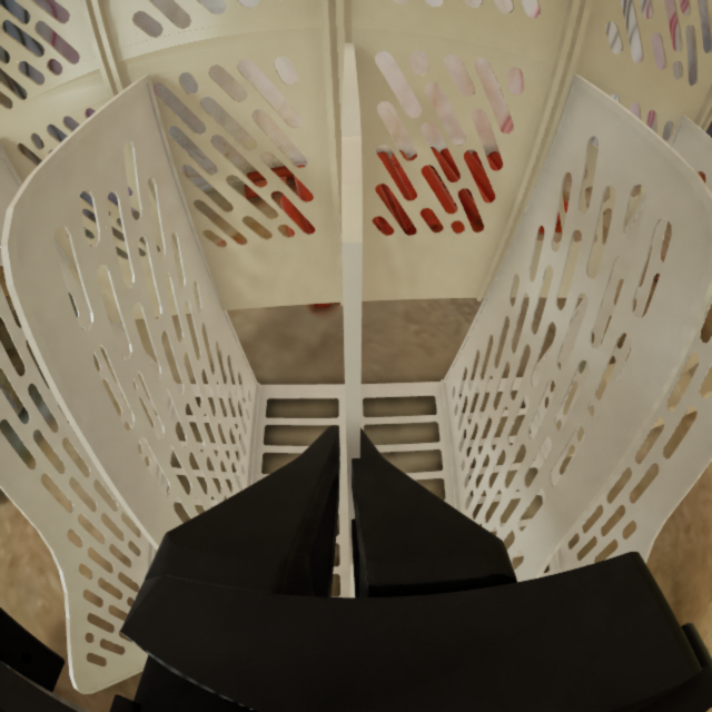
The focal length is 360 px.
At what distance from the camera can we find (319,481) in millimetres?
66

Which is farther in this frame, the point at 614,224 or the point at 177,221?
the point at 177,221

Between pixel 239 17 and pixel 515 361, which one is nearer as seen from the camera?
pixel 239 17

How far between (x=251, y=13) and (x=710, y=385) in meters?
0.531

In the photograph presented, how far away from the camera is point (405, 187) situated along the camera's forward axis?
0.454 meters

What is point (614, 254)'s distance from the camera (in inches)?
3.48

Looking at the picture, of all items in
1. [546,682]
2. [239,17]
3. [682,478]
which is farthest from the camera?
[682,478]

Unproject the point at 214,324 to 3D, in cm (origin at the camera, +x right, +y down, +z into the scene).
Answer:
(-8.1, -1.8, 19.1)

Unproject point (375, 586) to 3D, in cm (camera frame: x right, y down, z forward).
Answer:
(0.2, 2.7, 3.5)

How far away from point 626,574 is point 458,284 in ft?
0.596

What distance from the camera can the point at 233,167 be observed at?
126 millimetres

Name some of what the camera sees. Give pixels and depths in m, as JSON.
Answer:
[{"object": "cream perforated rack", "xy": [258, 267], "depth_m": 0.178}, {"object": "white plastic rack", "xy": [674, 170], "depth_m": 0.056}]

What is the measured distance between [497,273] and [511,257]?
1.7 centimetres

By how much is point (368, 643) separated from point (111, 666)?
0.263m

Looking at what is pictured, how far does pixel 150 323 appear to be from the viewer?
118 mm

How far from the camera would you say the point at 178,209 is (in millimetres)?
133

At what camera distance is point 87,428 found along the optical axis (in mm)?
77

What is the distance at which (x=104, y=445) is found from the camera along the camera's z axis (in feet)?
0.282
